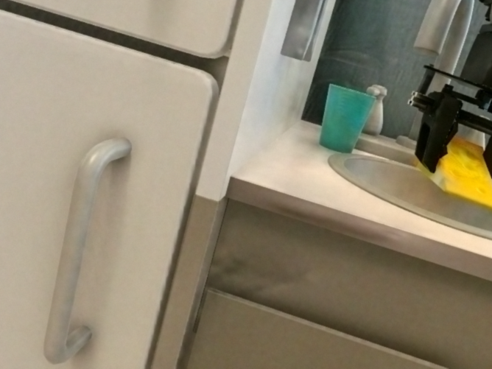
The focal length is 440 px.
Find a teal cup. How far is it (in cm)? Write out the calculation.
Location: (340, 112)
Edge pixels: (335, 150), (353, 89)
Apparent size = √((353 − 335)² + (150 − 89)²) = 64 px
True size ≈ 5.2 cm
Distance from the camera = focal length × true size / apparent size = 440 × 5.2 / 64 = 35.8 cm
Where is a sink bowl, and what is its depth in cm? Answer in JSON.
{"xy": [445, 209], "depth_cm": 36.8}
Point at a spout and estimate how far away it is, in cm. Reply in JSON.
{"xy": [454, 23], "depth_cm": 38.9}
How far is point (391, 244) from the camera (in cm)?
20.6
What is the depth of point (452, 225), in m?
0.23
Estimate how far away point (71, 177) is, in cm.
21.1
